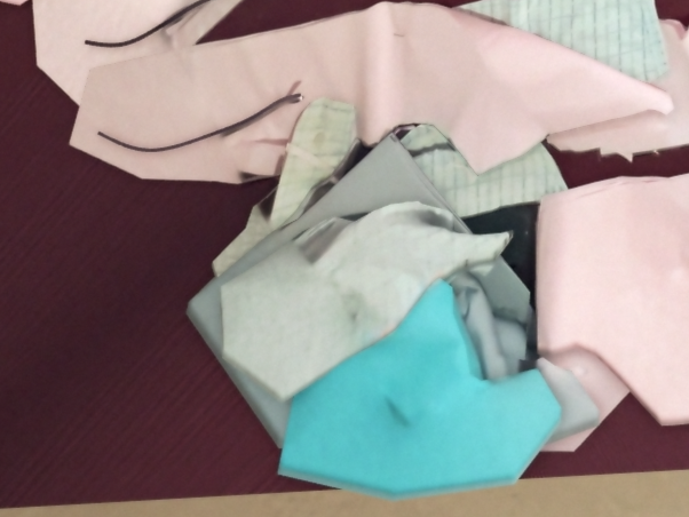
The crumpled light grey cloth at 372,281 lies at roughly 1.21 m from the camera.
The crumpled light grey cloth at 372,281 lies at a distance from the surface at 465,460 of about 0.18 m.
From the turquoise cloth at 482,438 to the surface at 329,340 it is 0.17 m.
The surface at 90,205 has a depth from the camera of 1.38 m.
